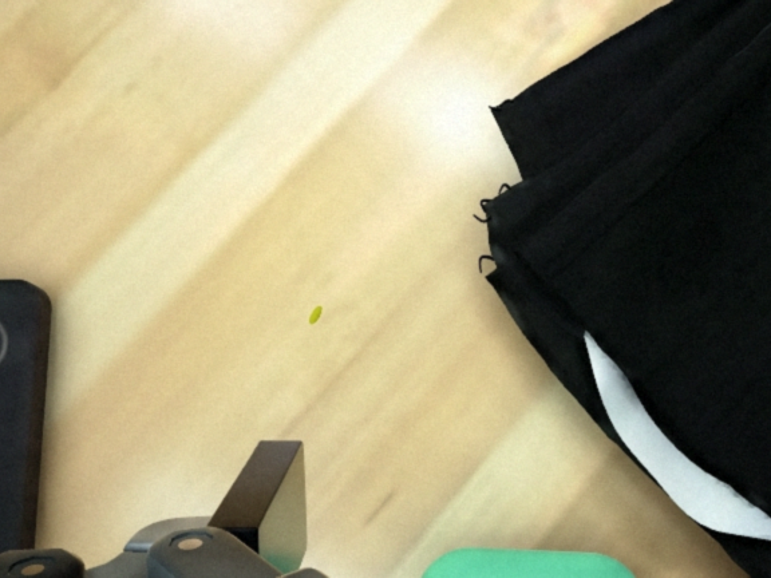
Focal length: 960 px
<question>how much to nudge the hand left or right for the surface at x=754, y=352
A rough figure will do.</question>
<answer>right: 6 cm</answer>
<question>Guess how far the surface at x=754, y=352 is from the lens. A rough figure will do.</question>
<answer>26 cm</answer>
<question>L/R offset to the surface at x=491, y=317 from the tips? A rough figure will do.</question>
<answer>left: 1 cm</answer>
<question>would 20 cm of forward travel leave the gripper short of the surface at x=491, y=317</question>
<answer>nope</answer>
